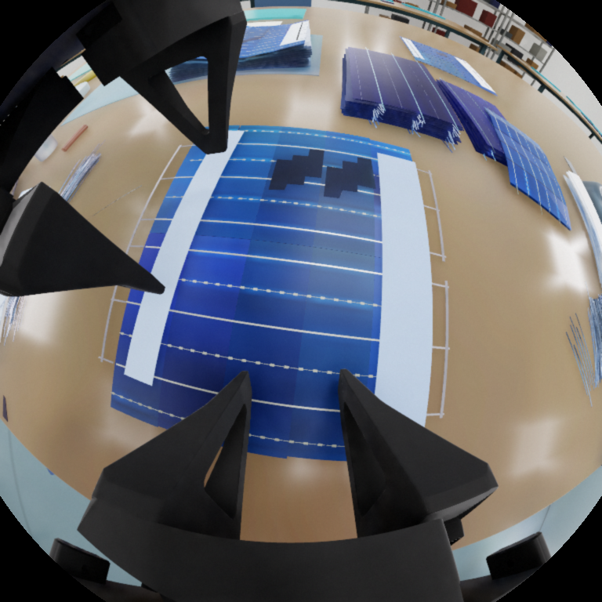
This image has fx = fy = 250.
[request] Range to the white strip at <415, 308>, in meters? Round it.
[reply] 0.12 m
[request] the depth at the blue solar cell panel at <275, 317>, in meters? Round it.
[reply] 0.12 m
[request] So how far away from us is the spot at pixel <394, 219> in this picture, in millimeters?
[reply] 136 mm
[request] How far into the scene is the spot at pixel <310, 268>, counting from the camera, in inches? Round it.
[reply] 5 in
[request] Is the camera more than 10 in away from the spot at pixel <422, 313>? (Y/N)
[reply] N
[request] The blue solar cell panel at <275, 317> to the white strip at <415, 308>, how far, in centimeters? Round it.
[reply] 7 cm
